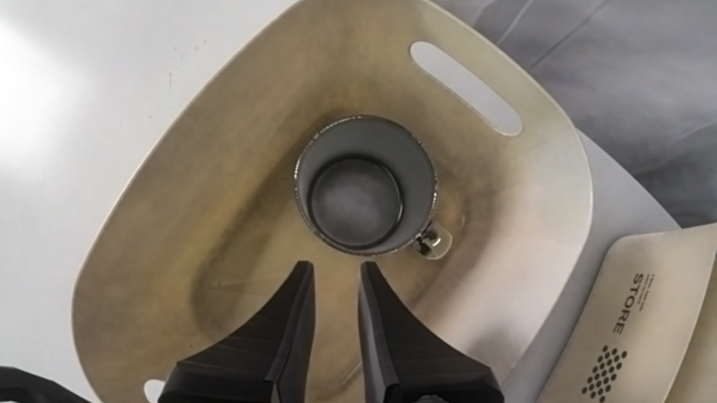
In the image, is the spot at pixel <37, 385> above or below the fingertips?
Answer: Below
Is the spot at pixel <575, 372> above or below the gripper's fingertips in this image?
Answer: Below
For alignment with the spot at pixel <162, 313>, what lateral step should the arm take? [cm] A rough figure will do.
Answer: 12 centimetres to the left
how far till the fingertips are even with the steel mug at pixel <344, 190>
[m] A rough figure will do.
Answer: 0.15 metres
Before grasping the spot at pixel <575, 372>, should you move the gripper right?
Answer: Yes
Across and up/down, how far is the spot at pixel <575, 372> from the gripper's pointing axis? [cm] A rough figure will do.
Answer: 21 centimetres to the right, 14 centimetres down
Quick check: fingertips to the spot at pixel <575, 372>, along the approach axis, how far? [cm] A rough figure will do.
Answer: 5 centimetres
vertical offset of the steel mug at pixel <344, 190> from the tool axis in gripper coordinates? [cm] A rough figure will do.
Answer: 2 centimetres down
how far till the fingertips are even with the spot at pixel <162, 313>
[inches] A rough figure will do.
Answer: 2 inches
